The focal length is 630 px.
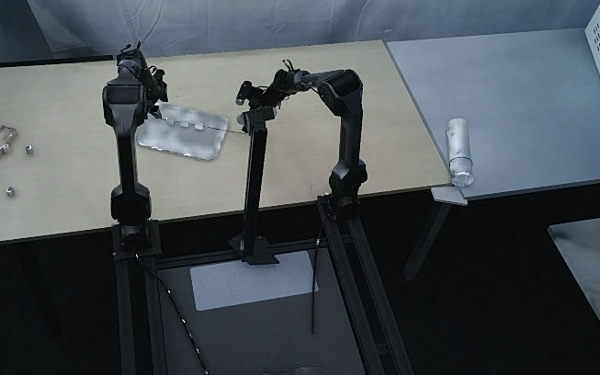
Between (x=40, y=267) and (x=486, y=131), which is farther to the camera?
(x=40, y=267)

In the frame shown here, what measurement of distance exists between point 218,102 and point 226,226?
29.61 inches

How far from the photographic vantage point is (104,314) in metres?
2.378

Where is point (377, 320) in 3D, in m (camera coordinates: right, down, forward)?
(0.302, 0.520, 2.505)

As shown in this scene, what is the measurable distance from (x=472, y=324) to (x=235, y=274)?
123.3cm

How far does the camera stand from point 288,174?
193.4 centimetres

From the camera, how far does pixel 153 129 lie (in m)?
1.975

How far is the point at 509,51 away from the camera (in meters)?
2.433

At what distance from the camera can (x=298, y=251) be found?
5.852ft

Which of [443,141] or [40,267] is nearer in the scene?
[443,141]

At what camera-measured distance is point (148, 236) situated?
5.581 feet

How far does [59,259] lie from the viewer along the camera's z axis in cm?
249.8

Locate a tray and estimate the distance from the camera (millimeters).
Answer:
[209, 142], 1970 millimeters

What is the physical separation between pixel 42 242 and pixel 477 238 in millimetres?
1839

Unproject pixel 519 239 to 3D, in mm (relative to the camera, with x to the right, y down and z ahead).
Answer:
(972, 229, 2840)

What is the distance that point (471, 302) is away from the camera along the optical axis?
8.555 ft

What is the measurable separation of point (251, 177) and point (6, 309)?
4.608 feet

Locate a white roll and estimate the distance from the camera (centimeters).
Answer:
(458,167), 194.5 centimeters

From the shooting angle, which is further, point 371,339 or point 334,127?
point 334,127
